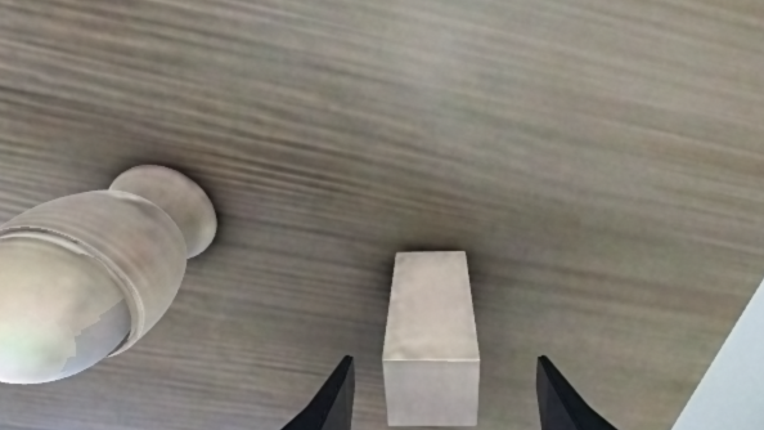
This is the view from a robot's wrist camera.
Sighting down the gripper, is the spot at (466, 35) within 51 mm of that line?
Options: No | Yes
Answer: No
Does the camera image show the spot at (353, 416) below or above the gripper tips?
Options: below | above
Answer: below
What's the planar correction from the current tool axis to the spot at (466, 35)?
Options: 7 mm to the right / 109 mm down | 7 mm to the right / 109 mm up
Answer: 7 mm to the right / 109 mm up
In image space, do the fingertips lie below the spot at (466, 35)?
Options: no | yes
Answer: yes
